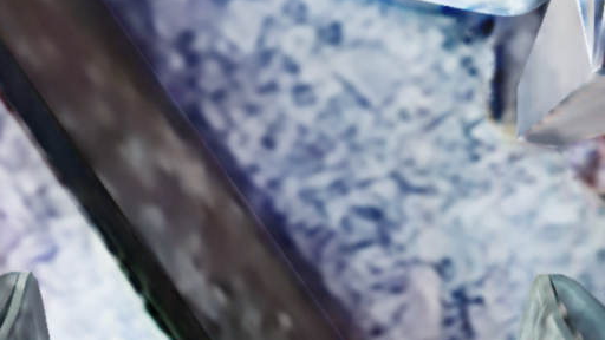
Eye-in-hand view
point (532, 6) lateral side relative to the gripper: right
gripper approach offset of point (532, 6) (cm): 23.8
